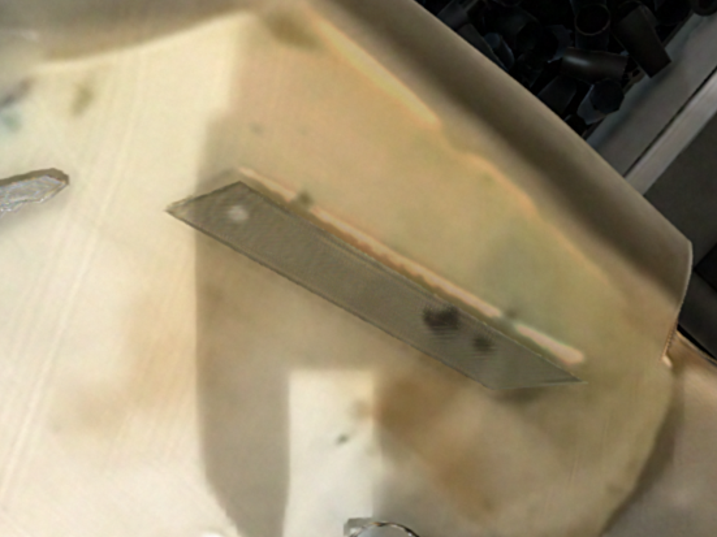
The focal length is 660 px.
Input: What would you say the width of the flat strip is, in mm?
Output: 14 mm
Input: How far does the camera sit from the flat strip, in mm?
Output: 158 mm
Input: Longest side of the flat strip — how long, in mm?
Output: 96 mm
